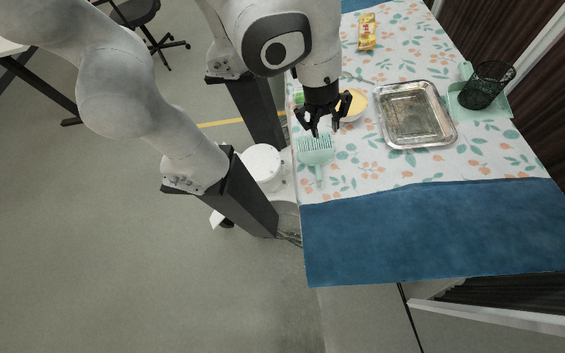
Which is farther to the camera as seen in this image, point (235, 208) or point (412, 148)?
point (235, 208)

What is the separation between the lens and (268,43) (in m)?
0.307

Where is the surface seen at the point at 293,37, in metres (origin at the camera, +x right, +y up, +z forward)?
(0.015, 0.201, 0.311)

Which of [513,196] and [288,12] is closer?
[288,12]

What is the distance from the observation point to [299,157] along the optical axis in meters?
0.653

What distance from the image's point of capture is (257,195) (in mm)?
944

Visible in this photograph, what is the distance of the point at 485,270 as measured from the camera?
45.4cm

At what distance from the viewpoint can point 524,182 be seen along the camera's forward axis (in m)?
0.516

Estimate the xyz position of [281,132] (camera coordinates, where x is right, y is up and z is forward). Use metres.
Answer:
(-0.007, 0.279, 1.353)

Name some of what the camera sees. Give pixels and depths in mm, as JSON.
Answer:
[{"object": "metal tray", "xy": [413, 106], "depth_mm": 670}, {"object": "mint green dustpan", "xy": [500, 112], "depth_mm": 607}, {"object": "gold snack package", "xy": [368, 29], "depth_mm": 809}, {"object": "black mesh pen holder", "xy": [479, 104], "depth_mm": 606}, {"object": "mint green brush", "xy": [315, 159], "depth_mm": 638}]

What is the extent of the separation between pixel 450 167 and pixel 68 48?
32.54 inches

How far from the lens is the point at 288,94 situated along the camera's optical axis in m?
0.803

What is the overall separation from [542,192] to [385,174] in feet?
1.101

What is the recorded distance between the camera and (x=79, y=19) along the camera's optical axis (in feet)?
1.012

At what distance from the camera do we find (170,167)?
1.958ft

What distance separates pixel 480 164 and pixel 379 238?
12.73 inches

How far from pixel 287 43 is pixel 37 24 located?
1.034 ft

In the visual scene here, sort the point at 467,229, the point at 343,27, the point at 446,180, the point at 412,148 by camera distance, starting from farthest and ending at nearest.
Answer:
the point at 343,27 > the point at 412,148 > the point at 446,180 > the point at 467,229
